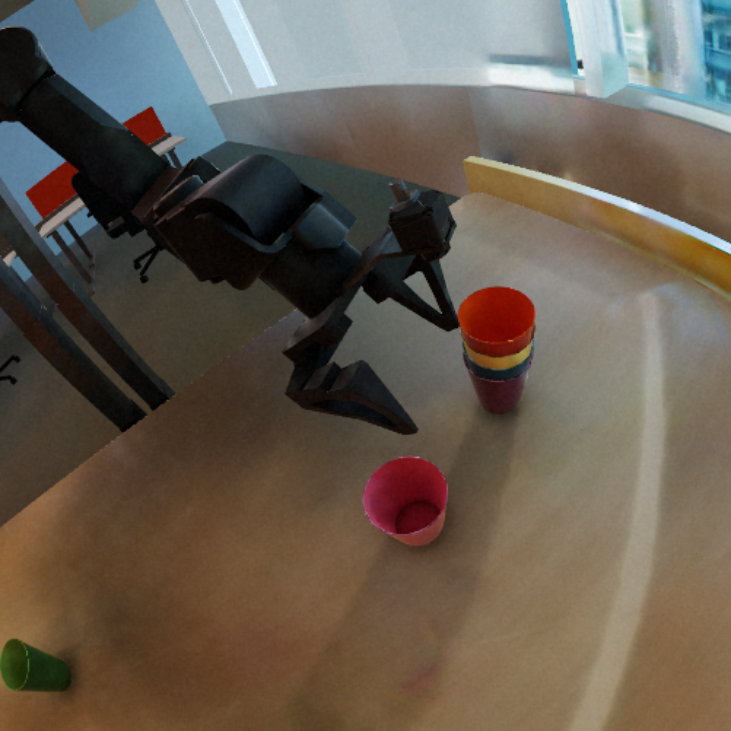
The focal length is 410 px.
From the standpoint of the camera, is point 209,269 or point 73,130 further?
point 73,130

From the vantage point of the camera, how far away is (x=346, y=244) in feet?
0.837

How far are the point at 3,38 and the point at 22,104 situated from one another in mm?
116

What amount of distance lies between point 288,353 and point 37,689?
1.813ft

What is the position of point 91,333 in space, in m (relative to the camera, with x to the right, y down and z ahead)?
(-0.530, -0.054, 0.660)

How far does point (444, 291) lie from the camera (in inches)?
12.06

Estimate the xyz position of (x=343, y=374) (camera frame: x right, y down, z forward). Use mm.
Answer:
(-13, 5, 238)

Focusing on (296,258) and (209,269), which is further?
(209,269)

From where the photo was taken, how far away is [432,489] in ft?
1.286

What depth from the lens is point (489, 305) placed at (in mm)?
409

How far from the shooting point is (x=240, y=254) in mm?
226

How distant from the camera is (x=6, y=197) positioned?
45.5 cm

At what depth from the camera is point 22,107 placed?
0.309m

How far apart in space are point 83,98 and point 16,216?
27.8cm

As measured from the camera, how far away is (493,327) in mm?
428

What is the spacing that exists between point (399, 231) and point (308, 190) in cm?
9.0
